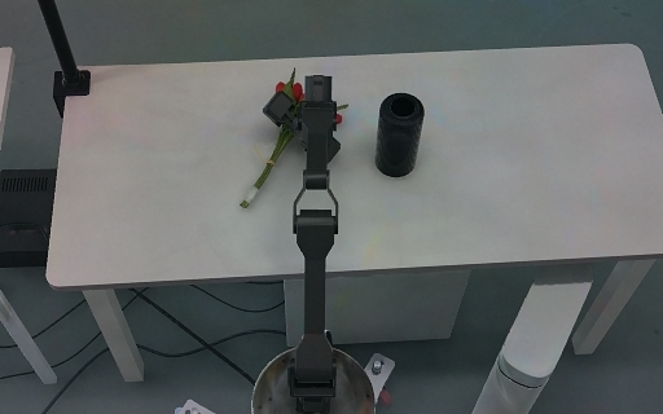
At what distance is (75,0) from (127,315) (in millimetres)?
1302

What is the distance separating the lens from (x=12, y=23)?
324.4 centimetres

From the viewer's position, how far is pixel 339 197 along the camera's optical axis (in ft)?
6.541

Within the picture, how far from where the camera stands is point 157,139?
206.7cm

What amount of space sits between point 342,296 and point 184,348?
54.9 centimetres

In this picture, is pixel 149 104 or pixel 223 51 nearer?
pixel 149 104

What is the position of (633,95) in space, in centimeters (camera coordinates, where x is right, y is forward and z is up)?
(72.2, 216.3, 26.8)

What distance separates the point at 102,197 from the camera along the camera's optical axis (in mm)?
1981

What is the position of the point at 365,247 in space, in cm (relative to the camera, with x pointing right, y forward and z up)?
(7.3, 192.8, -8.7)

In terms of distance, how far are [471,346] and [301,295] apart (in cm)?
59.9

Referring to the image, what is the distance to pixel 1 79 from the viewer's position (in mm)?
2150

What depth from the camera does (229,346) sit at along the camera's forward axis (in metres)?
2.607

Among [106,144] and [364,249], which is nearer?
[364,249]

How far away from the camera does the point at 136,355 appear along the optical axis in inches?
96.16

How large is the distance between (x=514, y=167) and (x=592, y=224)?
213 millimetres

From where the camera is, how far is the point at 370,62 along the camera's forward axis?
220.0 cm

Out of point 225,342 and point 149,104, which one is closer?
point 149,104
